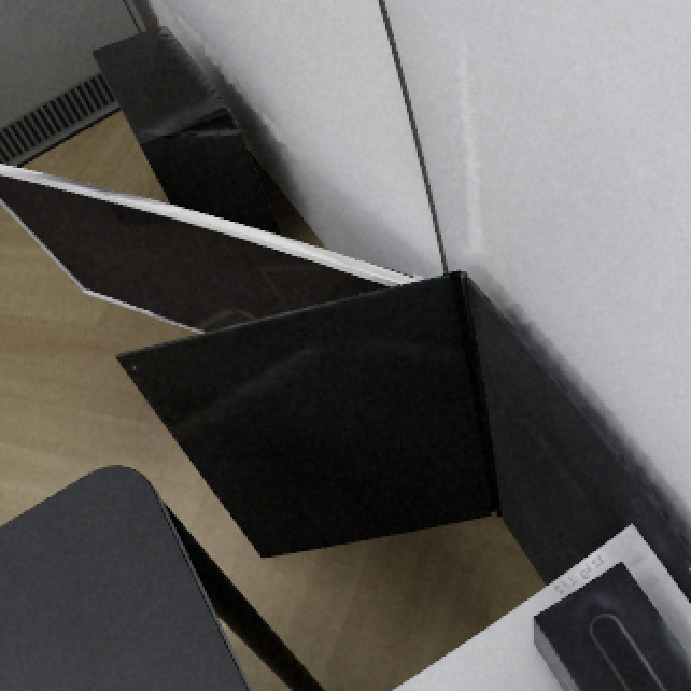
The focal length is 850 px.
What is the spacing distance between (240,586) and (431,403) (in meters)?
0.56

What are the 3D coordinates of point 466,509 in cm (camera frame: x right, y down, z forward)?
(21.1, 27.8, 144.8)

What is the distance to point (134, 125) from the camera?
1.76m

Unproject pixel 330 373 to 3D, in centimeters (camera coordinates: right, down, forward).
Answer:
(-2.0, 3.7, 112.2)

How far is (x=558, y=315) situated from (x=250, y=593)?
87.0 cm

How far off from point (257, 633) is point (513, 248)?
0.56 m

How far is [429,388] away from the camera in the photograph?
3.835 ft

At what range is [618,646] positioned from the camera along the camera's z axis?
69.9 cm

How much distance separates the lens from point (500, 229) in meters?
0.91

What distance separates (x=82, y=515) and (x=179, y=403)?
393 mm

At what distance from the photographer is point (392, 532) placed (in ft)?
4.89

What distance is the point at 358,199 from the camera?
143.7 centimetres

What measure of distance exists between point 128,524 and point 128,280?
118.6cm

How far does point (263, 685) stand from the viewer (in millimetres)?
1369

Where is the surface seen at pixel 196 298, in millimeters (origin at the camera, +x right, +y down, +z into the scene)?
(-300, -98, 1712)

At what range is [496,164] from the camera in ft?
2.70

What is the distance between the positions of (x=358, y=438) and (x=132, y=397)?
0.77 metres

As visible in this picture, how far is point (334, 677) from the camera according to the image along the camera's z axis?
135.4 centimetres
